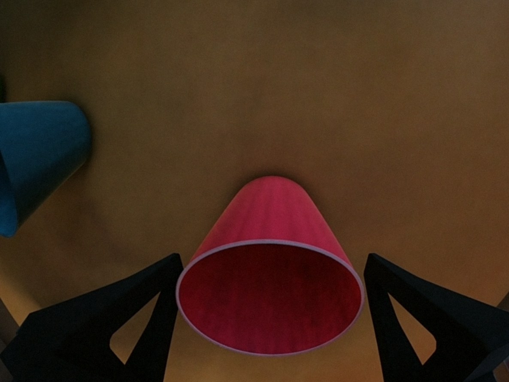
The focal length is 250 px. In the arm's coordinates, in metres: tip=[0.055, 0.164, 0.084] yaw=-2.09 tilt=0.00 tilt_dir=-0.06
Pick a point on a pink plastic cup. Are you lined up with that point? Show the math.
Pink plastic cup: at (245, 290)
Spot straight below the gripper: (274, 204)
Error right in the picture ~ -0.018 m
Error up in the picture ~ -0.035 m
Picture right, in the arm's axes = (cos(yaw), sin(yaw)) = (cos(-2.09), sin(-2.09)) = (-0.496, -0.868)
Picture up, in the arm's axes = (-sin(yaw), cos(yaw)) = (0.868, -0.496)
Move = error right * picture right + error up * picture up = -0.018 * (-0.496, -0.868) + (-0.035) * (0.868, -0.496) = (-0.021, 0.033) m
New position = tip + move = (0.055, 0.164) + (-0.021, 0.033) = (0.034, 0.197) m
Length of the move = sqrt((-0.021)**2 + 0.033**2) = 0.039 m
Lined up (within 0.02 m)? 0.039 >= 0.02, so no
